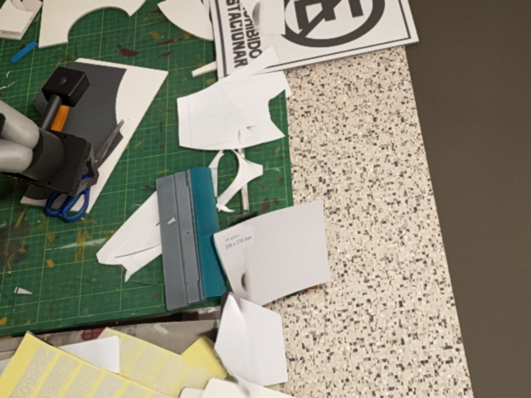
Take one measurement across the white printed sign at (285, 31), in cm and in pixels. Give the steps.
True span ≈ 26.7 cm
Edge pixels: (214, 40), (412, 16)
Apparent span = sqrt((412 - 214)^2 + (40 - 16)^2) = 199 px
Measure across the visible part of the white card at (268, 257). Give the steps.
True span ≈ 11.9 cm
Edge pixels: (225, 273), (325, 237)
Apparent span = sqrt((325 - 225)^2 + (273 - 237)^2) = 106 px
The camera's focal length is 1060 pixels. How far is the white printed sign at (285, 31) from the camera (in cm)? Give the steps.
Distance = focal length * true span / apparent span = 1060 * 26.7 / 199 = 142.2 cm
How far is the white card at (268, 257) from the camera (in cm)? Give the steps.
Distance = focal length * true span / apparent span = 1060 * 11.9 / 106 = 119.0 cm
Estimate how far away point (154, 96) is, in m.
1.41
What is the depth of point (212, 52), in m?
1.43
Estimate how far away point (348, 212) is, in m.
1.23
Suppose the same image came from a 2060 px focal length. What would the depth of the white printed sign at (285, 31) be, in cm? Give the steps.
Distance = focal length * true span / apparent span = 2060 * 26.7 / 199 = 276.4 cm
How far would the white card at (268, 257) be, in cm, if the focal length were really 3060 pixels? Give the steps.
Distance = focal length * true span / apparent span = 3060 * 11.9 / 106 = 343.5 cm
